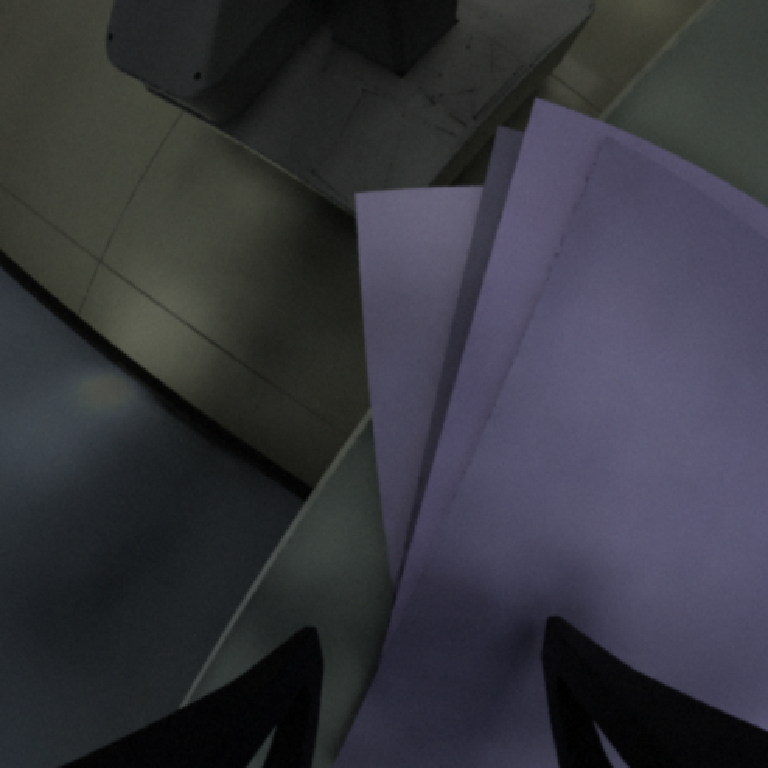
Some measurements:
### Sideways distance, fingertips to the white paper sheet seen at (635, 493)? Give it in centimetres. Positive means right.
4.8

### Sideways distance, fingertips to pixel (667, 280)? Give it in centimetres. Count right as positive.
5.0

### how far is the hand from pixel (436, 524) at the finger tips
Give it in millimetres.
30

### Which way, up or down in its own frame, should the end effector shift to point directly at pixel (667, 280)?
up

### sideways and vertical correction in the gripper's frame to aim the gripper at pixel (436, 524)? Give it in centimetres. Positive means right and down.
[0.2, -2.9]

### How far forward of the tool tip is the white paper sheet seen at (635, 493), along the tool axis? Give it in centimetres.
0.7

